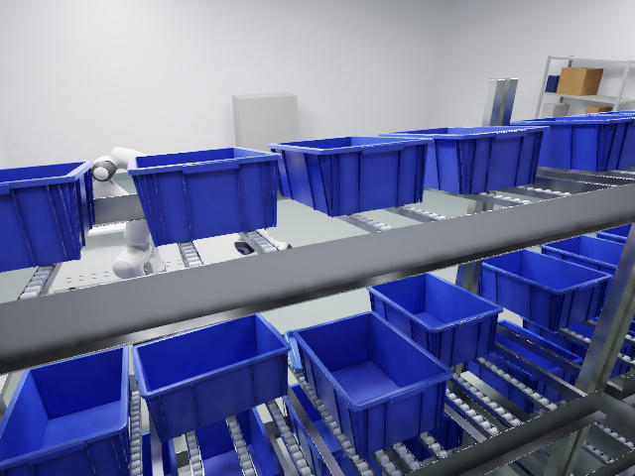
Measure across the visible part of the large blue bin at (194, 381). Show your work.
Physical size ≈ 52.6 cm
Edges: (141, 397), (287, 341)
Size in the image = sqrt((287 - 141)^2 + (397 - 341)^2) = 156 px
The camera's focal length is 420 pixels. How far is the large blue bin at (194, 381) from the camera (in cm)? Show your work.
Depth = focal length * physical size / size in the image = 420 * 52.6 / 156 = 141.6 cm
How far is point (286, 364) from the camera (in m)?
1.611
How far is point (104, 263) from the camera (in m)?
3.218
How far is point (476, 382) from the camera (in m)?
2.758
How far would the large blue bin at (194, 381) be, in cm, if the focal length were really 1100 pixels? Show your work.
Depth = focal length * physical size / size in the image = 1100 * 52.6 / 156 = 370.9 cm
